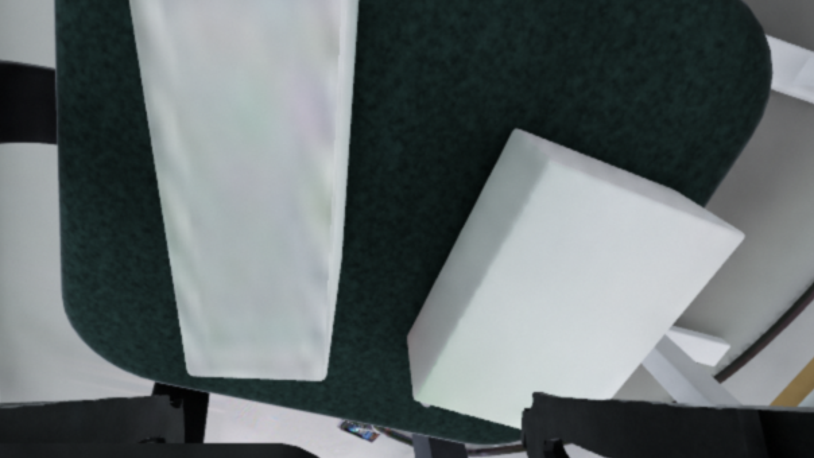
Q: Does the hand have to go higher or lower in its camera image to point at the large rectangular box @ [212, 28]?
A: Shift up.
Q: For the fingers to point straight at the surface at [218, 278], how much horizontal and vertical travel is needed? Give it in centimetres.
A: 6.5 cm to the left and 2.9 cm up, then it's aligned.
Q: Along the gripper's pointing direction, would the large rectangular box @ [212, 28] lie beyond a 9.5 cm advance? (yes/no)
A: no
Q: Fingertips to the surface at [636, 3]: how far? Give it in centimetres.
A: 32.4 cm.
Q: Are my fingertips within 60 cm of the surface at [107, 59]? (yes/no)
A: yes
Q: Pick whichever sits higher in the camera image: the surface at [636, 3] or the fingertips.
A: In the camera image, the surface at [636, 3] appears higher than the fingertips.
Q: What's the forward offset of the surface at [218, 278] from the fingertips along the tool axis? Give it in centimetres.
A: Still 8.5 cm.
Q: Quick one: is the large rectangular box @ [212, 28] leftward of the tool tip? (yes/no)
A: yes
